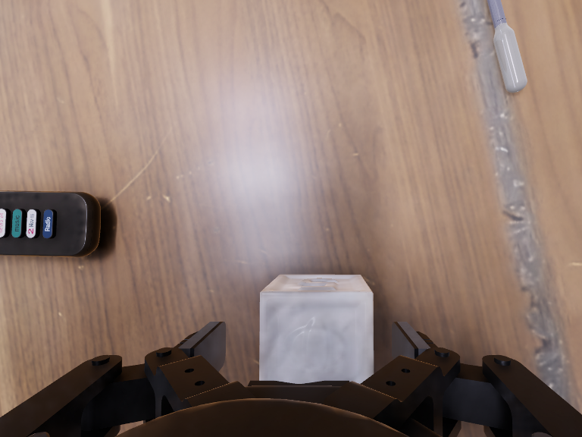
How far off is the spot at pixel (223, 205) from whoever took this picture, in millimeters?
202 mm

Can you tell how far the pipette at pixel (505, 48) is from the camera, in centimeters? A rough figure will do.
17 cm

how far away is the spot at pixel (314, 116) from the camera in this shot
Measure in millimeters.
196 mm

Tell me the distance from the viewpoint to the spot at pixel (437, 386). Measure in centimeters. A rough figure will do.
8 cm

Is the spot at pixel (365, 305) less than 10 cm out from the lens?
no

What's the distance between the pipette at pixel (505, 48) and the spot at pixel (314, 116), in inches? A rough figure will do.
5 in

